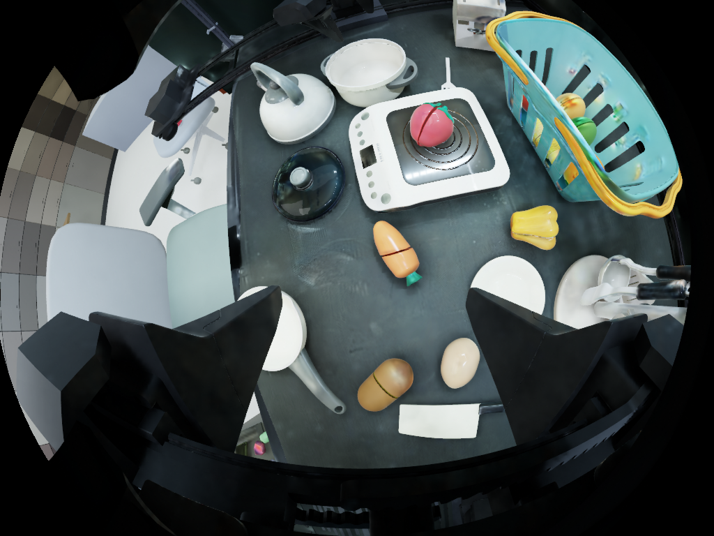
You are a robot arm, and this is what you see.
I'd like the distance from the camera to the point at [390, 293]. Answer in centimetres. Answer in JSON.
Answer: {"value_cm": 29.8}
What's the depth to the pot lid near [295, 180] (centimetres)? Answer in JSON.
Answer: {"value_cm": 30.9}
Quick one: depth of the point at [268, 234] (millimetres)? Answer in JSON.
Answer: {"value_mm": 351}
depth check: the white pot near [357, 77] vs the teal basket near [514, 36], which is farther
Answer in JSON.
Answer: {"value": "white pot"}
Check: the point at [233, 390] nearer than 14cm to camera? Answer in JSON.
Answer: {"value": true}
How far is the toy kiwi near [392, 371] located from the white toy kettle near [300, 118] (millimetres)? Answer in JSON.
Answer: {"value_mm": 346}
